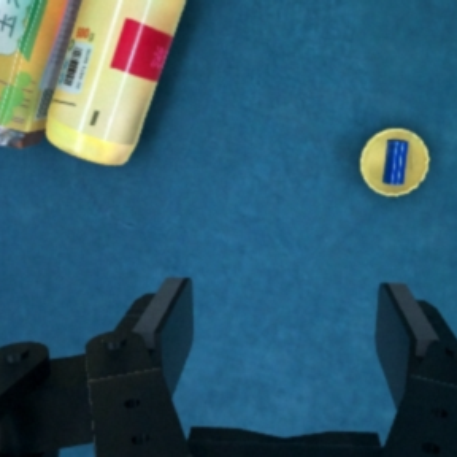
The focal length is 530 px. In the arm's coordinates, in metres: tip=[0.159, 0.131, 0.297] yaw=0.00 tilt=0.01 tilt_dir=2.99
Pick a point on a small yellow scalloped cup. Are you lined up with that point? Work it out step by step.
Small yellow scalloped cup: pixel (419, 154)
Where the gripper would land: (290, 171)
Offset right in the image ≈ 0.091 m
Offset up in the image ≈ 0.016 m
Image right, in the arm's axes = (cos(yaw), sin(yaw)) = (cos(0.00), sin(0.00)) = (1.000, 0.000)
Image up, in the arm's axes = (-sin(yaw), cos(yaw)) = (0.000, 1.000)
Move = offset right × image right + offset up × image up = 0.091 × (1.000, 0.000) + 0.016 × (0.000, 1.000) = (0.091, 0.016) m
Target = tip + move = (0.159, 0.131) + (0.091, 0.016) = (0.250, 0.147) m
Length of the move = √(0.091² + 0.016²) = 0.092 m
Lined up (within 0.02 m)? 0.092 ≥ 0.02, so no
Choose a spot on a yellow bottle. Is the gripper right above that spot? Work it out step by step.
Yellow bottle: pixel (115, 108)
Where the gripper would land: (290, 171)
Offset right in the image ≈ -0.110 m
Offset up in the image ≈ 0.045 m
Image right, in the arm's axes = (cos(yaw), sin(yaw)) = (cos(0.00), sin(0.00)) = (1.000, 0.000)
Image up, in the arm's axes = (-sin(yaw), cos(yaw)) = (0.000, 1.000)
Move = offset right × image right + offset up × image up = -0.110 × (1.000, 0.000) + 0.045 × (0.000, 1.000) = (-0.110, 0.045) m
Target = tip + move = (0.159, 0.131) + (-0.110, 0.045) = (0.049, 0.176) m
Length of the move = √((-0.110)² + 0.045²) = 0.119 m
Lined up (within 0.02 m)? 0.119 ≥ 0.02, so no
